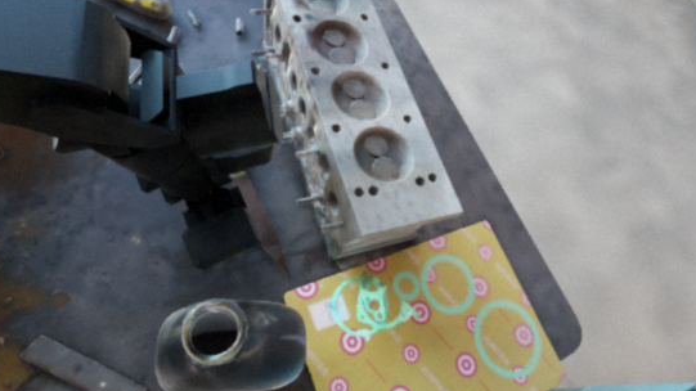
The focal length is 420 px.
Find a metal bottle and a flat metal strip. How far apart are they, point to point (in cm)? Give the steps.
Metal bottle: pixel (197, 347), depth ≈ 43.2 cm
Flat metal strip: pixel (119, 390), depth ≈ 39.8 cm
Difference across the image ≈ 6.7 cm
Depth difference = 43.2 - 39.8 = 3.4 cm
Distance = √(difference across the image² + depth difference²) = √(6.7² + 3.4²) = 7.5 cm
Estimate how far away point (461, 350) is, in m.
0.509
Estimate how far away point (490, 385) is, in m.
0.502
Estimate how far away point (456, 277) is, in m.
0.546
